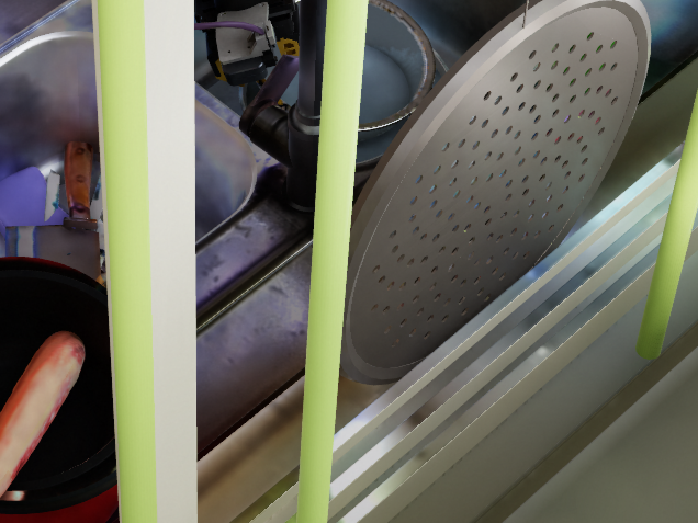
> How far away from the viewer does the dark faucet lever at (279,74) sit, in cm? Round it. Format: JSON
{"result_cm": 226}
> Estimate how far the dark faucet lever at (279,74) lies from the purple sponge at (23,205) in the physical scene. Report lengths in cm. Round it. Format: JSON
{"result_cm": 35}
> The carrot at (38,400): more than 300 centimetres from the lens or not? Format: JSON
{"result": false}
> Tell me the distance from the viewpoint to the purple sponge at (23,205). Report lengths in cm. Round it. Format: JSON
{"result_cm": 246}
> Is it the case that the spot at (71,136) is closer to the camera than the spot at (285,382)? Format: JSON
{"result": false}
